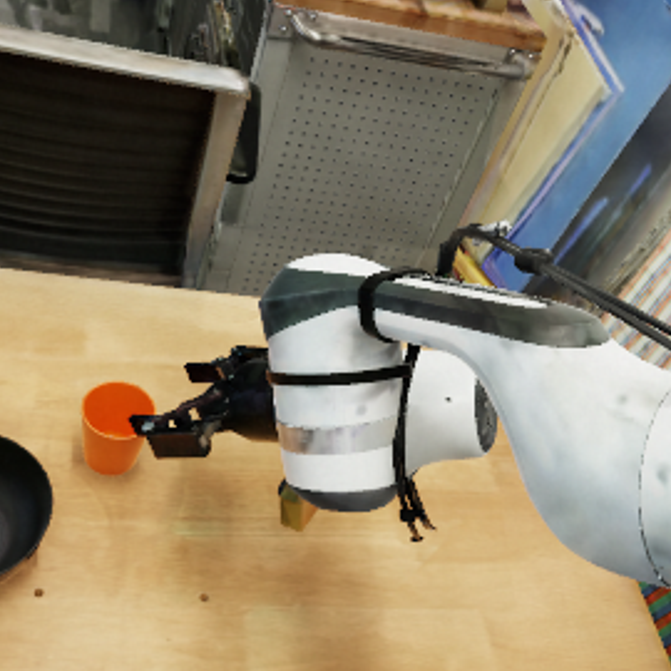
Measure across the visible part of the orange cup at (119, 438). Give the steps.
Physical span ≈ 10.0 cm
Endpoints: (119, 380), (119, 474)
Span in the image = 474 - 380 = 94 px
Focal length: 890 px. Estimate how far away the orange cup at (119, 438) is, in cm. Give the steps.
Distance = focal length · physical span / span in the image = 890 · 10.0 / 94 = 94.7 cm
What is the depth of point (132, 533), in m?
0.925
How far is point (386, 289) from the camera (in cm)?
56.4
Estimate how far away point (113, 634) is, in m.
0.844
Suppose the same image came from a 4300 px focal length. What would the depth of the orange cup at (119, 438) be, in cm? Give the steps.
Distance = focal length · physical span / span in the image = 4300 · 10.0 / 94 = 457.4 cm
